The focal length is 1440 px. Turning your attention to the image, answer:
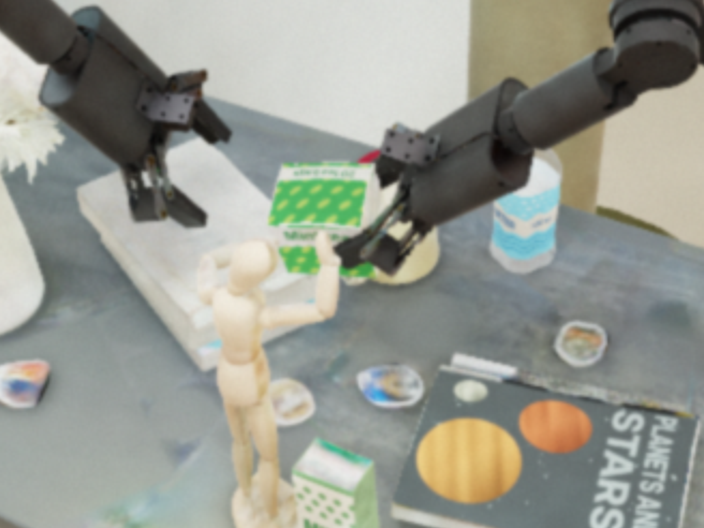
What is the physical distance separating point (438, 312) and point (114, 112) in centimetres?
40.2

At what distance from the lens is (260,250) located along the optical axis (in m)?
0.99

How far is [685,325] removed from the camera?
1382mm

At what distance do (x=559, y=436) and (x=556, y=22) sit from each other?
1.507ft

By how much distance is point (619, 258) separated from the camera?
1457mm

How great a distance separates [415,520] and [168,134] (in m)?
0.39

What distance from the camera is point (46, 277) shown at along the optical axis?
1458mm

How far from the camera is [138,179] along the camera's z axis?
124.3 cm

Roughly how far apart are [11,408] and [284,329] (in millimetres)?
266

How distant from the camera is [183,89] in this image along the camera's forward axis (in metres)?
1.28

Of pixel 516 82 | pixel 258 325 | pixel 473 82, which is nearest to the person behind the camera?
pixel 258 325

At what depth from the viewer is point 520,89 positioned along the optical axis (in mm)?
1125

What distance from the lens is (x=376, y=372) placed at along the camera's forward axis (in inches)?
52.76

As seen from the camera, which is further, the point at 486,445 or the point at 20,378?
the point at 20,378

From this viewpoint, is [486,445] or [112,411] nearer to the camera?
[486,445]

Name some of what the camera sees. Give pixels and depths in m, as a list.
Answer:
- dark book (503, 492): 1.175 m
- colourful rounded ornament (13, 393): 1.329 m
- wooden figure model (247, 310): 1.022 m
- small rounded ornament (406, 389): 1.326 m

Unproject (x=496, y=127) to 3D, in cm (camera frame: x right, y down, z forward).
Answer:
(11.0, -10.3, 109.2)

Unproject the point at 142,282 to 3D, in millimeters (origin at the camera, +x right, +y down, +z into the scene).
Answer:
(-205, 18, 1405)
